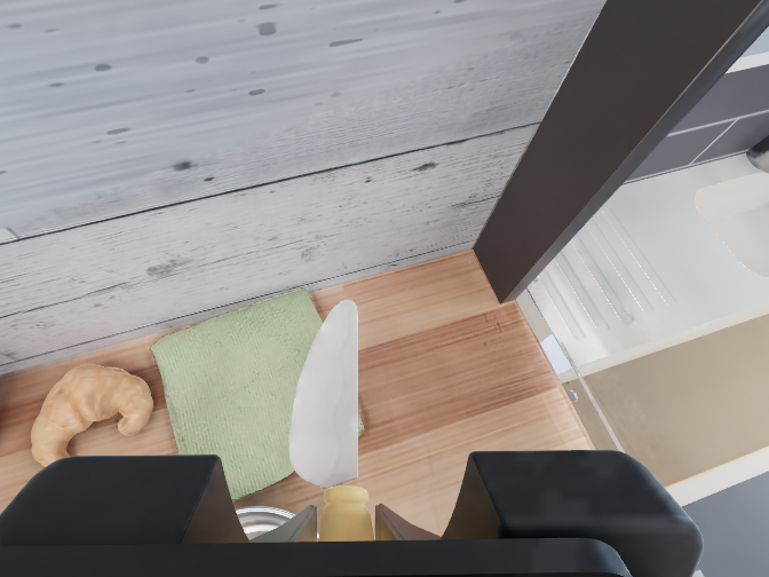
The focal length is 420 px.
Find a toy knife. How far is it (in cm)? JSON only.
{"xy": [315, 410], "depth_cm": 16.3}
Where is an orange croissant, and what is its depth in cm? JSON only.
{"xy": [79, 410], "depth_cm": 23.4}
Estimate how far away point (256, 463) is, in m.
0.236
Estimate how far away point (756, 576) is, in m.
0.664
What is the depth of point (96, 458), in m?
0.047
